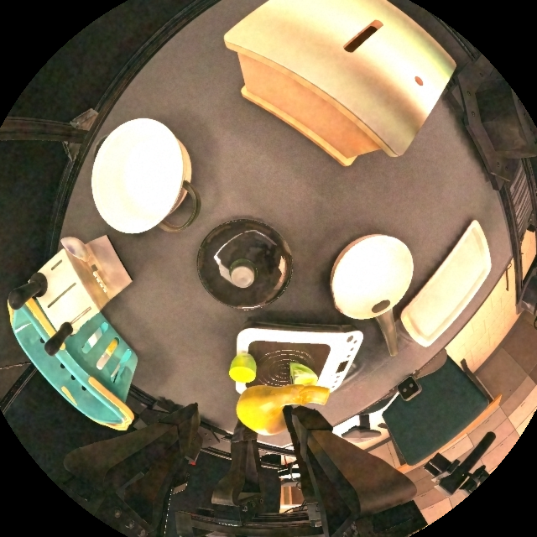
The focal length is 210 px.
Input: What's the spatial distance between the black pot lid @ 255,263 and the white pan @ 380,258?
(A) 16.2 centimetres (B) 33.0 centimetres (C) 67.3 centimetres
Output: (A) 16.2 centimetres
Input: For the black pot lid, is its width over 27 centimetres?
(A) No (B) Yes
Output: (A) No
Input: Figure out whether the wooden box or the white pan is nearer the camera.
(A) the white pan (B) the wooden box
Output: (B) the wooden box
